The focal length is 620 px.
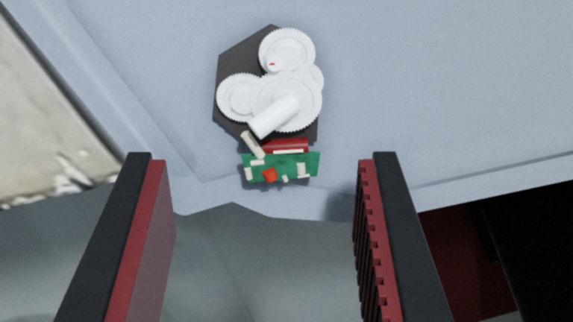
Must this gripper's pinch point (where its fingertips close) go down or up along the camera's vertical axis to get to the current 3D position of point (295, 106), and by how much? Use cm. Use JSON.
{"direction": "up", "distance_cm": 2.0}

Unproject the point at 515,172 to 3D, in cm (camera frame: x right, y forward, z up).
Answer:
(5.9, 16.0, -0.3)

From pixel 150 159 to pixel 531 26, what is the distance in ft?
0.280

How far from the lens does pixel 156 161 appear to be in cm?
12.4

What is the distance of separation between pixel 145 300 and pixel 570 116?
0.107 m

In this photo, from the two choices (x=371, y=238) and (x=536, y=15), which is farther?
(x=536, y=15)

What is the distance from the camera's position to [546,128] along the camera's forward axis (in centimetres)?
15.2

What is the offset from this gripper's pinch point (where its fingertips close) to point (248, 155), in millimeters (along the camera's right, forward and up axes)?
(-4, 14, 10)

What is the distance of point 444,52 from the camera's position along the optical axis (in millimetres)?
138

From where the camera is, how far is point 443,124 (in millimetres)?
150

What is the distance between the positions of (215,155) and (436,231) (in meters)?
0.767

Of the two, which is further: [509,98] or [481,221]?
[481,221]

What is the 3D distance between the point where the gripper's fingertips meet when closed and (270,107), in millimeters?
20

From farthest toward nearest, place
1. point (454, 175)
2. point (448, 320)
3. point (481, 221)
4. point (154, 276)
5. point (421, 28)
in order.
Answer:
point (481, 221) → point (454, 175) → point (421, 28) → point (154, 276) → point (448, 320)

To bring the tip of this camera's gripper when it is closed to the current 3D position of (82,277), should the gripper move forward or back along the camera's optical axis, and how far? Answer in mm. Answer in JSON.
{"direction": "back", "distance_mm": 32}

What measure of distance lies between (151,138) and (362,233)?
60 mm

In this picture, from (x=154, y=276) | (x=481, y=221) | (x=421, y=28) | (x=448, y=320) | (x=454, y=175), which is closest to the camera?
(x=448, y=320)

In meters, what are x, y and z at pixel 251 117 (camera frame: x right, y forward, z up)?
(-0.008, 0.141, 0.010)

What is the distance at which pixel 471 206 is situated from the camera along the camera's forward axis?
2.741ft

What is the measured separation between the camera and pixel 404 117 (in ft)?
0.488

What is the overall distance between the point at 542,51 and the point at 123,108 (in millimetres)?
95

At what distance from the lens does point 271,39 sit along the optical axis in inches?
5.08

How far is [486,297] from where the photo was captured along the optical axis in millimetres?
969

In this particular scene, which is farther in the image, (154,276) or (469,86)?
(469,86)

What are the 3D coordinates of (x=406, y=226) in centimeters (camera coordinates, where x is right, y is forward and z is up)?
(2.1, 10.8, -1.1)

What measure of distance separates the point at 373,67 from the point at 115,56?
57 mm

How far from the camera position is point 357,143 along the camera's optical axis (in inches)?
6.04
